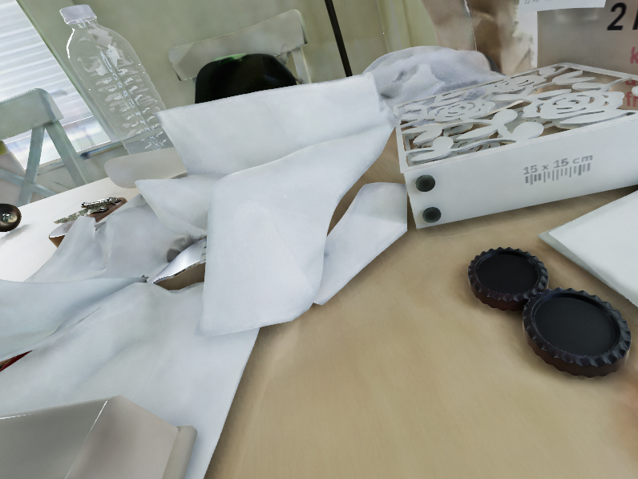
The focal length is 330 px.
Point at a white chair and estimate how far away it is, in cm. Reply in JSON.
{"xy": [2, 121], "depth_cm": 92.9}
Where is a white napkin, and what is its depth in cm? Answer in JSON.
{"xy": [287, 260], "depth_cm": 16.1}
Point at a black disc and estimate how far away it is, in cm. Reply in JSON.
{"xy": [598, 334], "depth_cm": 11.0}
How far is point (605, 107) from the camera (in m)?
0.175
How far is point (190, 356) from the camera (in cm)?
14.9
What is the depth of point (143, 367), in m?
0.153
